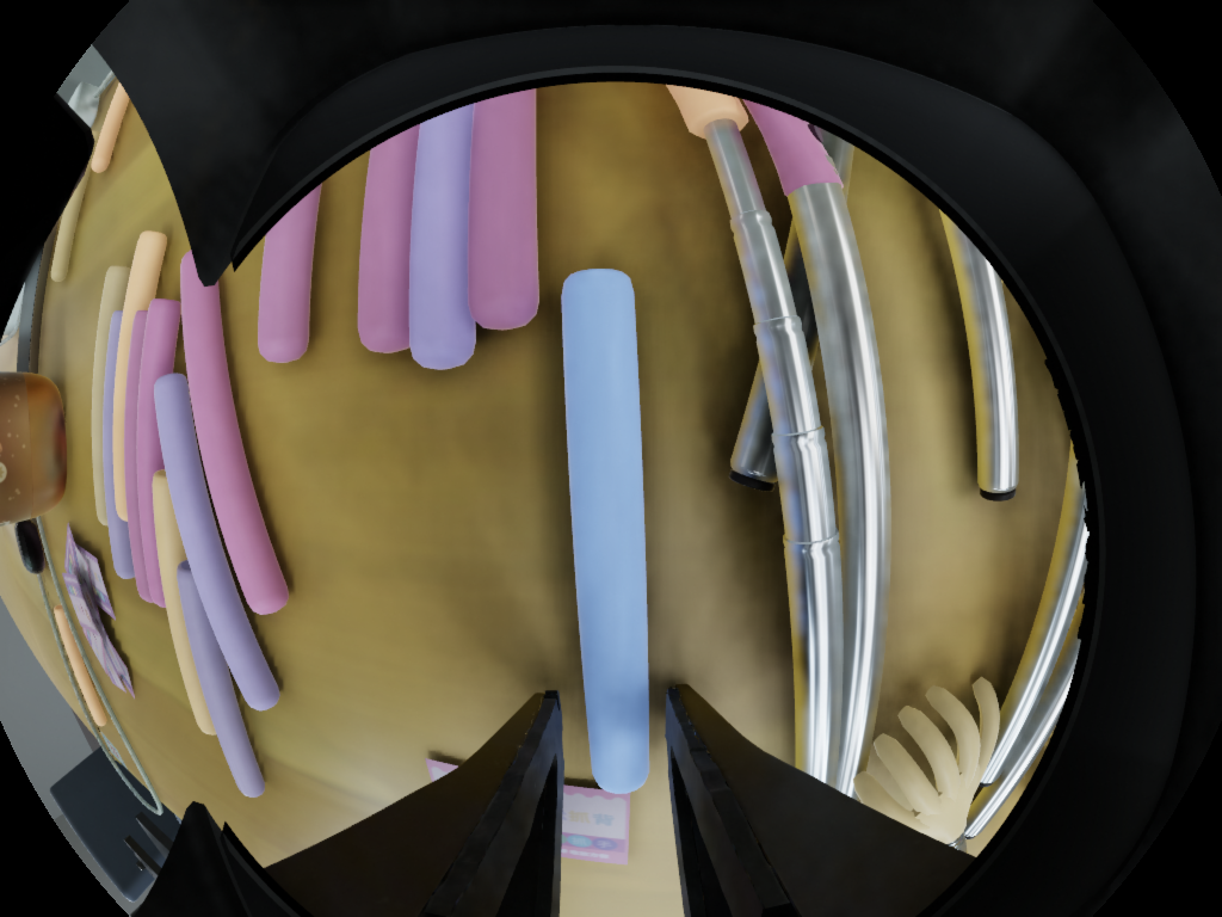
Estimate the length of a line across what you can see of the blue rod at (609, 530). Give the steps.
Physical size ~ 1.2 cm
Opposite edges: (572, 532), (644, 529)
Apparent size = sqrt((644 - 572)**2 + (532 - 529)**2) = 72 px
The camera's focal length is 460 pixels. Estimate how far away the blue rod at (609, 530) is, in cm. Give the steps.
Distance = focal length * physical size / apparent size = 460 * 1.2 / 72 = 7.7 cm
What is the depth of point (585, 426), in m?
0.074
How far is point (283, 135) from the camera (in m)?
0.012
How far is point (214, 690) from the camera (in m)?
0.101
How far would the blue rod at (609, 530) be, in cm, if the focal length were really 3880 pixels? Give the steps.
Distance = focal length * physical size / apparent size = 3880 * 1.2 / 72 = 64.7 cm
